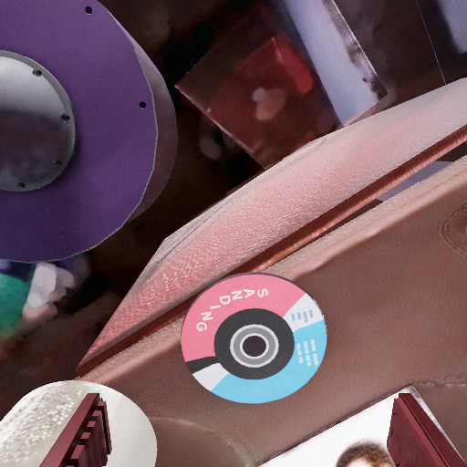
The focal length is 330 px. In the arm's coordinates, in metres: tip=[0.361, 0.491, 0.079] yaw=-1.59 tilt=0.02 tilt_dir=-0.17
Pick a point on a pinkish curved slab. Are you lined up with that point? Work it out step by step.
Pinkish curved slab: pixel (301, 195)
Where the gripper would land: (241, 300)
Error right in the picture ≈ 0.078 m
Error up in the picture ≈ 0.032 m
Picture right, in the arm's axes = (cos(yaw), sin(yaw)) = (cos(-1.59), sin(-1.59)) = (-0.019, -1.000)
Picture up, in the arm's axes = (-sin(yaw), cos(yaw)) = (1.000, -0.019)
Move = error right · picture right + error up · picture up = 0.078 · (-0.019, -1.000) + 0.032 · (1.000, -0.019) = (0.031, -0.079) m
New position = tip + move = (0.361, 0.491) + (0.031, -0.079) = (0.392, 0.412) m
Length of the move = √(0.031² + (-0.079)²) = 0.085 m
Lined up (within 0.02 m)? 0.085 ≥ 0.02, so no
